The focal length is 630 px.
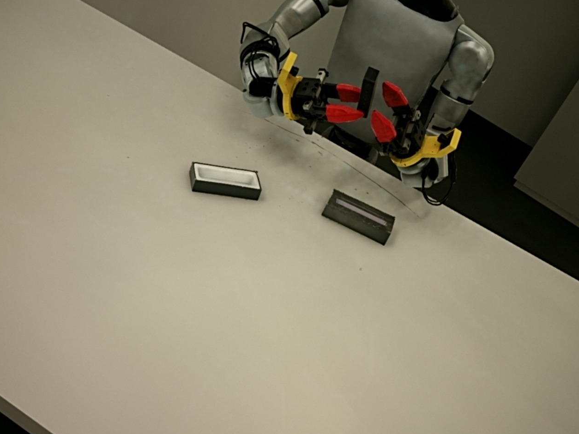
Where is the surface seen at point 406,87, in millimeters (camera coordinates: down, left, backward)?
(-240, -215, -1169)

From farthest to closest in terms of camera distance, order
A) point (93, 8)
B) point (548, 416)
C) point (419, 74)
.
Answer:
point (93, 8) > point (419, 74) > point (548, 416)

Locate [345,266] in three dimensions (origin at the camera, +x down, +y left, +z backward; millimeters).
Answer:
(73, -83, -937)

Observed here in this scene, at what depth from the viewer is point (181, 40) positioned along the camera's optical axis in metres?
2.35

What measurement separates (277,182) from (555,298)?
0.51m

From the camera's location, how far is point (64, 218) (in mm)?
815

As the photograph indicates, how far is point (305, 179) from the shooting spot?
3.576 feet

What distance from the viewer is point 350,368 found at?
77.9cm

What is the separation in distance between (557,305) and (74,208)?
2.540 feet

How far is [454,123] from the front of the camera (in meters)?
1.17

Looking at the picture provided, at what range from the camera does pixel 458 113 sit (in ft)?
3.78

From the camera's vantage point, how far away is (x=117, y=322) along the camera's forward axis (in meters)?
0.71

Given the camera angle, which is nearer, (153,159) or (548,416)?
(548,416)

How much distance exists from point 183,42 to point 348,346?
5.972ft

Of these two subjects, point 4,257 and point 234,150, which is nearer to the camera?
point 4,257

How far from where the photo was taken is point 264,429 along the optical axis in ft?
2.19

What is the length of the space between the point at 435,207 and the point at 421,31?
1.035ft
